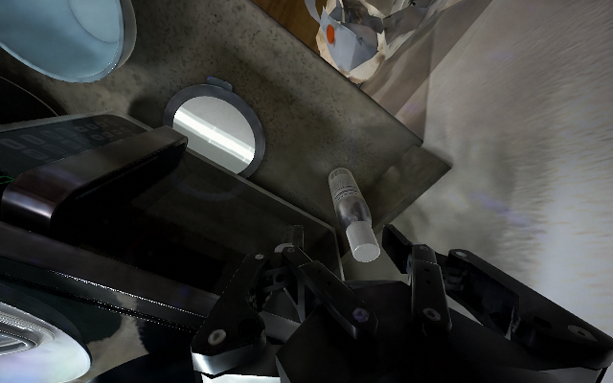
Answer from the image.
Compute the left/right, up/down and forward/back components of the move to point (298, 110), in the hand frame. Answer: Left 43 mm / up 137 mm / forward 218 mm.
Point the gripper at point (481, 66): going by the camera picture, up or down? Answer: Up.
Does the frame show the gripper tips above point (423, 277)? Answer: Yes.
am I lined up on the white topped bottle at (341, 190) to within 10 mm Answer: No.
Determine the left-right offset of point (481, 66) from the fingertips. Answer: Right 293 mm.
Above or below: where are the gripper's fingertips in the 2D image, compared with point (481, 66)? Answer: Below.
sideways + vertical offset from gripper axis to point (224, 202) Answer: Left 157 mm / down 12 mm.
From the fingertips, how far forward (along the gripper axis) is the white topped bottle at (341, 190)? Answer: 161 mm.
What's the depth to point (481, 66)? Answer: 348 mm.
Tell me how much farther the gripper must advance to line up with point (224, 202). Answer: 130 mm.
